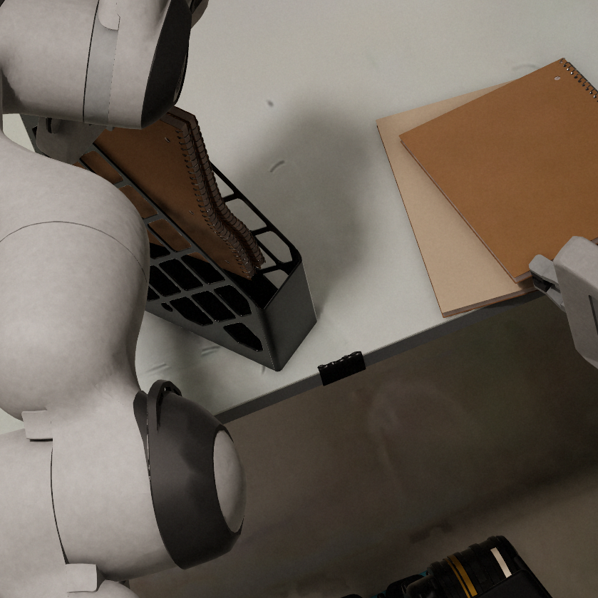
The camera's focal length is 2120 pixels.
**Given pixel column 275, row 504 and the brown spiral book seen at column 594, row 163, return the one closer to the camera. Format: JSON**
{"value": "brown spiral book seen at column 594, row 163"}

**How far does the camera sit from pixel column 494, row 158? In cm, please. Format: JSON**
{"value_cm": 214}

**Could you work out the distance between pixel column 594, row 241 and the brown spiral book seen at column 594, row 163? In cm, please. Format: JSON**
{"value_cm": 11}

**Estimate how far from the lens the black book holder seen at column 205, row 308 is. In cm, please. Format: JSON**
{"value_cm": 206}

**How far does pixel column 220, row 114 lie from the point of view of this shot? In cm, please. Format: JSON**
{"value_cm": 229}

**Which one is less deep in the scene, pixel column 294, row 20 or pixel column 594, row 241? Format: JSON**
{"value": "pixel column 594, row 241"}

